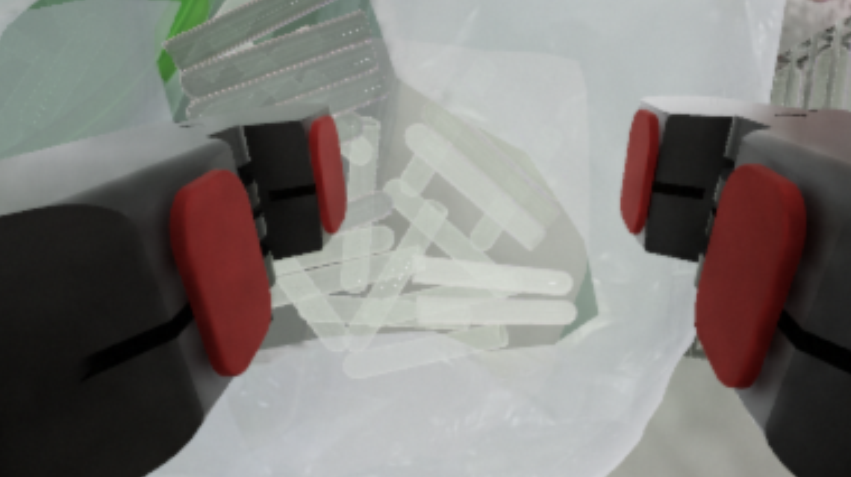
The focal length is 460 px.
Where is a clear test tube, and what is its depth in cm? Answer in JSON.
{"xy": [493, 305], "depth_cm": 20.0}
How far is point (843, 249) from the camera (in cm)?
5.4
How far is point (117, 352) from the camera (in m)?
0.065
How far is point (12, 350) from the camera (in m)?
0.053
